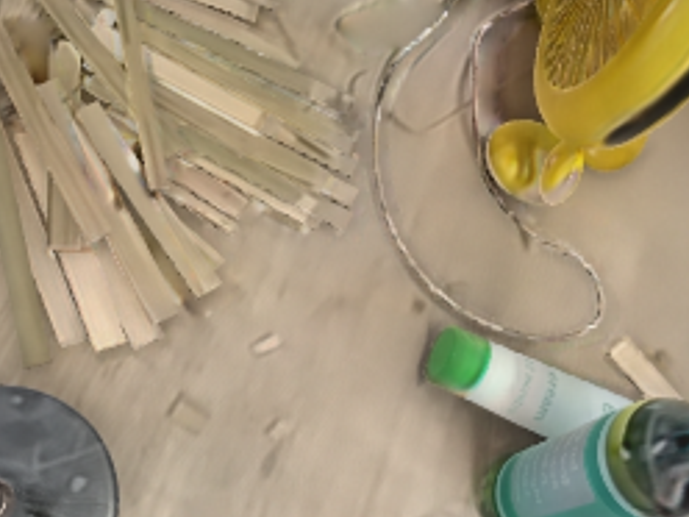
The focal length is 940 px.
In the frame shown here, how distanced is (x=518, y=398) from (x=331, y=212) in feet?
0.473

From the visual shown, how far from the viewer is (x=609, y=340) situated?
0.547 m

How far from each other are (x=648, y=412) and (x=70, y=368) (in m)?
0.272

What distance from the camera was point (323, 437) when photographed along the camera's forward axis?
0.484 m

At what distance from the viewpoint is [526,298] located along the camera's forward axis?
544 millimetres

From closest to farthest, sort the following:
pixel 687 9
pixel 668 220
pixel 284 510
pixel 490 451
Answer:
pixel 687 9 → pixel 284 510 → pixel 490 451 → pixel 668 220

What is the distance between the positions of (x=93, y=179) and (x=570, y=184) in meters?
0.254

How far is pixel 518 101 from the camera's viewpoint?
1.953 feet

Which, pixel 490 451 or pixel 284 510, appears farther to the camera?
pixel 490 451

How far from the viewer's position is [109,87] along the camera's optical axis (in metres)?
0.522

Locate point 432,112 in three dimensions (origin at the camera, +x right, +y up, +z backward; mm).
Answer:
(53, 89, -576)

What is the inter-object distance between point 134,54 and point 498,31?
0.234 meters

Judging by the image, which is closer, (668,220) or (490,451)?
(490,451)

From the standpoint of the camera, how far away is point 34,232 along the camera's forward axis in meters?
0.485

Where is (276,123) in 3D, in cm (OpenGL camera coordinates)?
(-3.9, 7.7, -54.4)

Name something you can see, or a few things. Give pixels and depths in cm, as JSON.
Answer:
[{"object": "tall green bottle", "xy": [540, 490], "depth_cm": 43.5}, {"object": "yellow desk fan", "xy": [623, 79], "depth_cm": 45.1}]

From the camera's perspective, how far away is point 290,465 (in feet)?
1.557

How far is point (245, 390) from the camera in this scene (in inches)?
19.04
